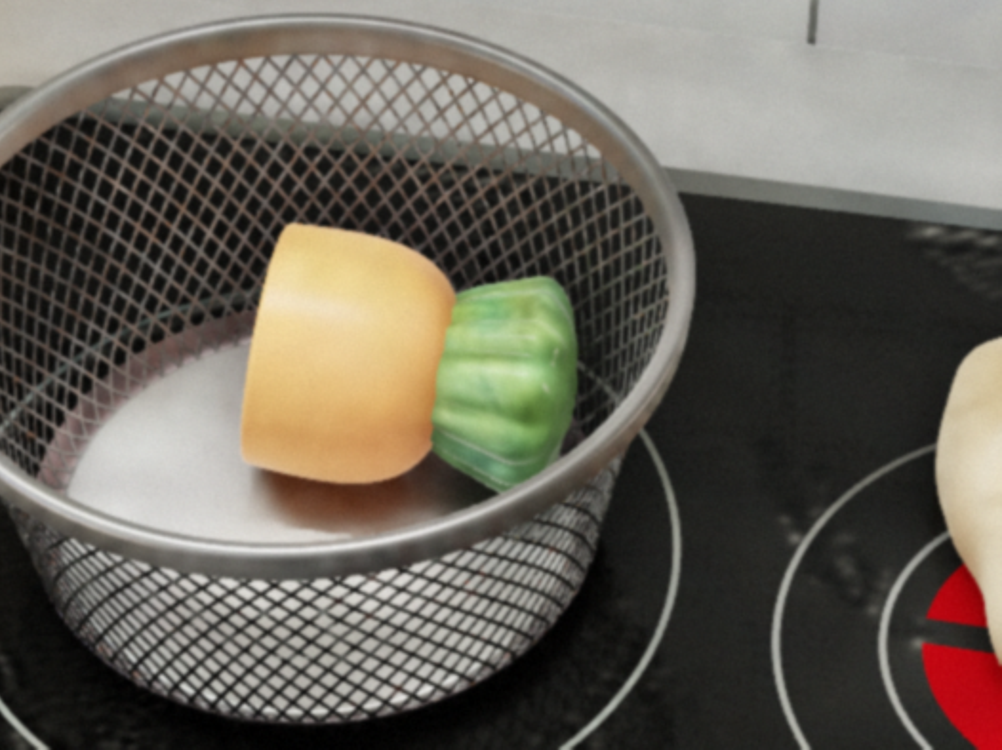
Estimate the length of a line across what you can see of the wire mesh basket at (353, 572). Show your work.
True span ≈ 10.6 cm
Edges: (127, 677), (415, 22)
Span in the image = √((415 - 127)² + (677 - 22)²) = 716 px
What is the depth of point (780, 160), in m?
0.606
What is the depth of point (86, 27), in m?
0.634
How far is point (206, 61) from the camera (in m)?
0.546
